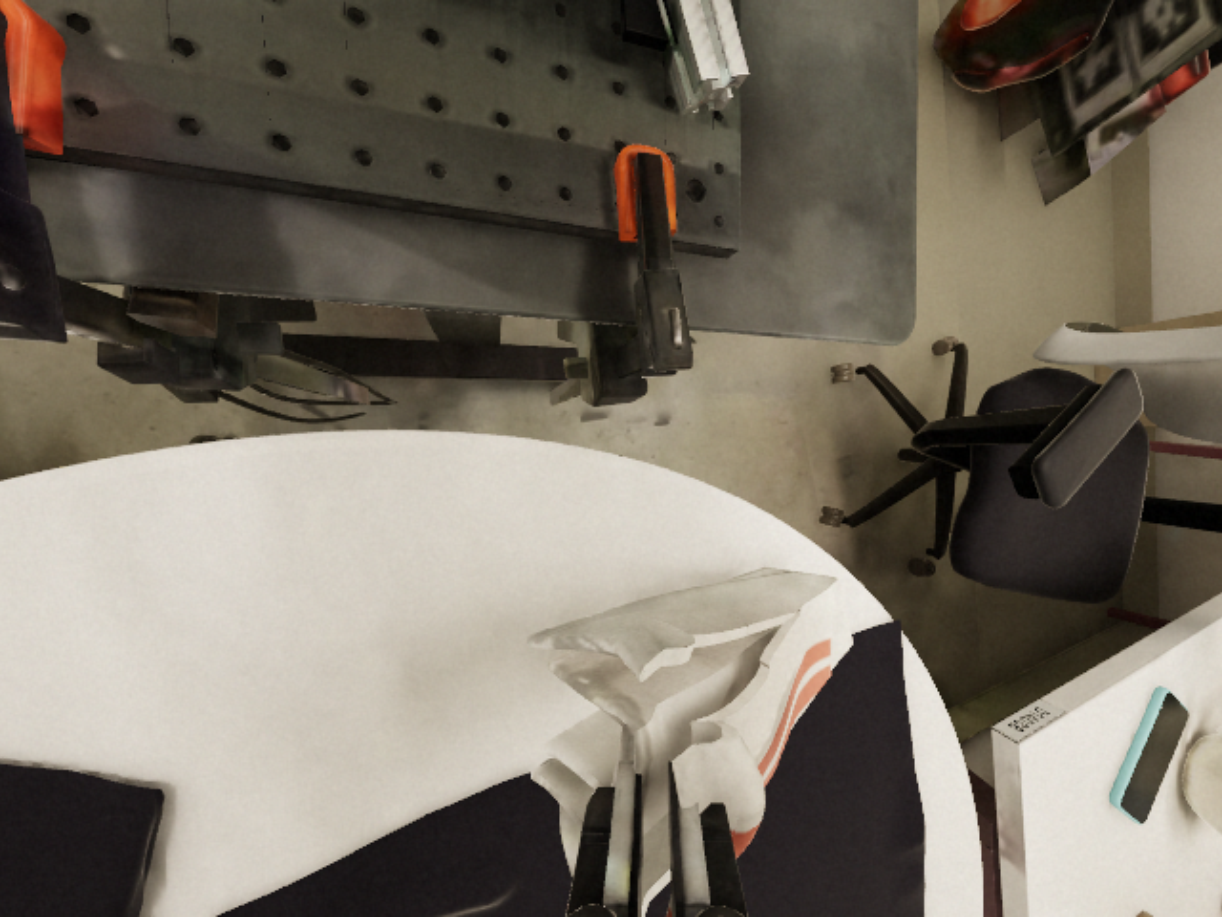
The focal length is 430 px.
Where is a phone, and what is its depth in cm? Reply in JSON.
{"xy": [1148, 751], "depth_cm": 46.7}
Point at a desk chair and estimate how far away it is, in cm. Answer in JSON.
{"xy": [1035, 503], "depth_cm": 78.6}
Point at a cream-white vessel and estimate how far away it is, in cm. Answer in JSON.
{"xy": [1215, 776], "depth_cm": 48.3}
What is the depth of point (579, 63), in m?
0.19
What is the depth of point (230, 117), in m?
0.15
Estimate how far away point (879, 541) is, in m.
1.32
